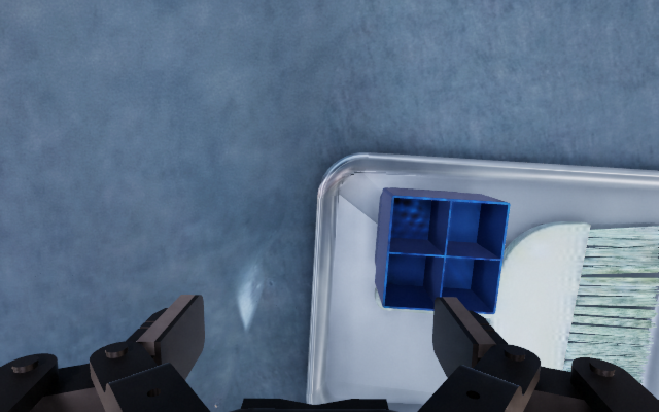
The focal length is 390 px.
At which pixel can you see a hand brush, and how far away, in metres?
(529, 310), 0.270 metres

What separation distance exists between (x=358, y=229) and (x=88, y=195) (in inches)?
7.44

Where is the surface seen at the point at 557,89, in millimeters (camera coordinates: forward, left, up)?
(257, -152, 78)

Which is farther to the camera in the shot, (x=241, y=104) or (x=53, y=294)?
(x=53, y=294)

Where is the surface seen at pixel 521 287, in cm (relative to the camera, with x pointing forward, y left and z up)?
(26.7, -13.2, -5.6)

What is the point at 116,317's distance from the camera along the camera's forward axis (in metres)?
0.282

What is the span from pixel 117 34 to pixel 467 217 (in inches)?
10.01

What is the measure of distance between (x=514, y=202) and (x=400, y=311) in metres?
0.111

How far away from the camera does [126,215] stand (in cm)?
27.0

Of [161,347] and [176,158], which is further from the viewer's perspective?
[176,158]

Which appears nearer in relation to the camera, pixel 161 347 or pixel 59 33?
pixel 161 347

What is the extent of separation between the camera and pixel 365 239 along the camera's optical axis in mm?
272

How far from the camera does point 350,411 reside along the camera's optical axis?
7.9cm

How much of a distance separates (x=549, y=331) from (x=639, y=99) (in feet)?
0.551

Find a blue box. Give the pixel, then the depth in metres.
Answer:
(411, 242), 0.236 metres

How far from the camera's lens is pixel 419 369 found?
28.7 centimetres

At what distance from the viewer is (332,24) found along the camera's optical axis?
251 millimetres

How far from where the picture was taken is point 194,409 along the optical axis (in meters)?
0.070

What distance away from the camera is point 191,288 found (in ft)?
0.913
